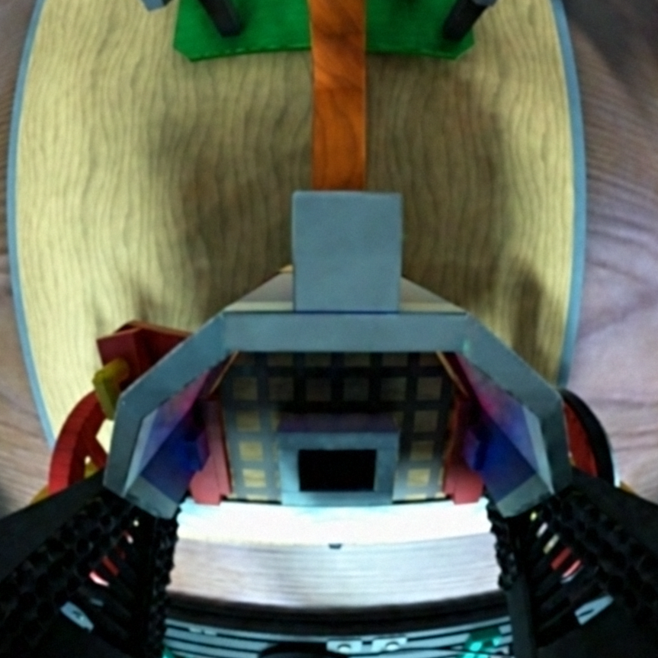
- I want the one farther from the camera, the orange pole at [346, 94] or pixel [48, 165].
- Farther: pixel [48, 165]
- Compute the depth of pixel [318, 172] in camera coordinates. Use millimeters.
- It's roughly 79 mm from the lens.
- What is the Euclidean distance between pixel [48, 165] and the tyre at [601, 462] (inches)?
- Just about 8.9 in.
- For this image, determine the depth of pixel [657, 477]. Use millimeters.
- I'd estimate 163 mm.
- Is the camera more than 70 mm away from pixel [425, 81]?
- yep
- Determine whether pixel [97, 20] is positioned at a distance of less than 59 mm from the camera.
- nope
